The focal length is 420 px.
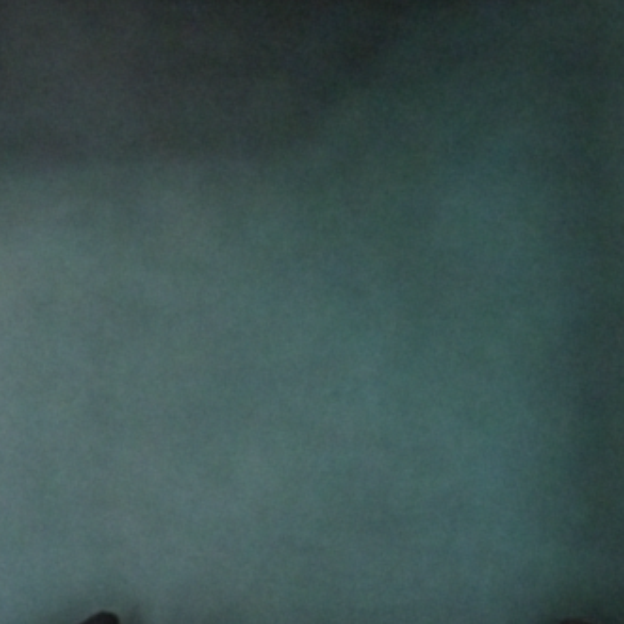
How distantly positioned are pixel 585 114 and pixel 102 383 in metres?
0.095

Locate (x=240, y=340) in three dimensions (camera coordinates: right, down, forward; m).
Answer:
(-0.013, 0.006, 0.071)

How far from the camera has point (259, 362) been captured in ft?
0.231

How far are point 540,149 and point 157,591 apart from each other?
3.92 inches

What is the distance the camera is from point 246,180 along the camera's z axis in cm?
7.4

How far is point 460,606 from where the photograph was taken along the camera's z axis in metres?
0.069

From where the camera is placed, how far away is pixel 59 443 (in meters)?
0.065

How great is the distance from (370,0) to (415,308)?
5.5cm

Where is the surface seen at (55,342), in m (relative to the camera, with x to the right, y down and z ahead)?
(-0.045, 0.006, 0.067)

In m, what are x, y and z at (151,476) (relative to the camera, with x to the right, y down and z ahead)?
(-0.028, 0.028, 0.066)

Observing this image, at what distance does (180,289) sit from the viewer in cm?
7.1

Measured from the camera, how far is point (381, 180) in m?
0.077

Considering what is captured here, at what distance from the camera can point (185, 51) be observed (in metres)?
0.076

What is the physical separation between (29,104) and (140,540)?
78mm

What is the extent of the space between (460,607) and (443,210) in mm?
67

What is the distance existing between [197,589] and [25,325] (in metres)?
0.053

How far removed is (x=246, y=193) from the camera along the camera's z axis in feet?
0.243

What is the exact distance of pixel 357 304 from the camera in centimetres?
7.4
